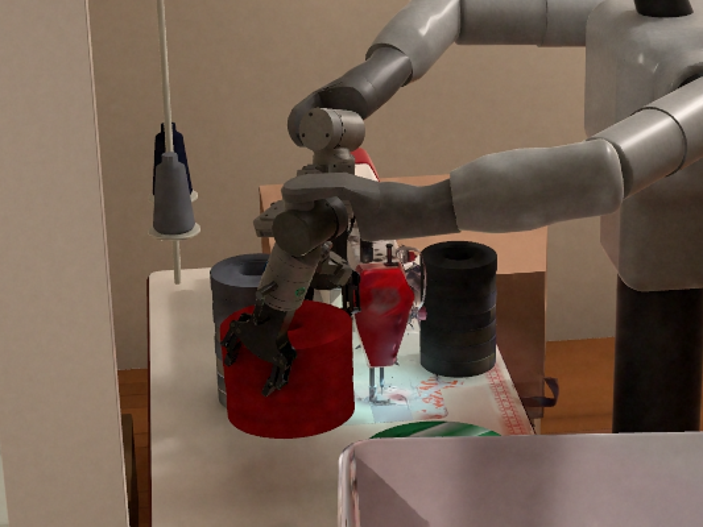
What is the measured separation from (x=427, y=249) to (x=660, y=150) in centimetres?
62.7

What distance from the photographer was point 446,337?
8.870ft

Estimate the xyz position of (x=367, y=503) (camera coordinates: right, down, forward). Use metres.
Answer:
(0.018, 0.278, 2.126)

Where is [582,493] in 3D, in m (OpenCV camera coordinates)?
(0.267, 0.266, 2.128)

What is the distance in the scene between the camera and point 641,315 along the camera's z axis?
2.63m

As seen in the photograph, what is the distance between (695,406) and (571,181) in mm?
727

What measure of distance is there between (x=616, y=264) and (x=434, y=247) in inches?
11.39

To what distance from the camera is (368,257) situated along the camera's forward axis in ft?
8.39

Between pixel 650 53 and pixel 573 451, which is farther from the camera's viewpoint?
pixel 650 53

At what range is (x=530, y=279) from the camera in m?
3.24

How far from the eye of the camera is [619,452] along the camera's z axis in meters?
2.11

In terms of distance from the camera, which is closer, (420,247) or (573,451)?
(573,451)

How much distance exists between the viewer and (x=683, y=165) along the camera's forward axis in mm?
2225

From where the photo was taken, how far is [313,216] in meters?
2.14

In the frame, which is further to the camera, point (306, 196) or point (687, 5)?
point (687, 5)

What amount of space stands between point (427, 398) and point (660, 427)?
0.34 meters

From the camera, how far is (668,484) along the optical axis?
2126mm
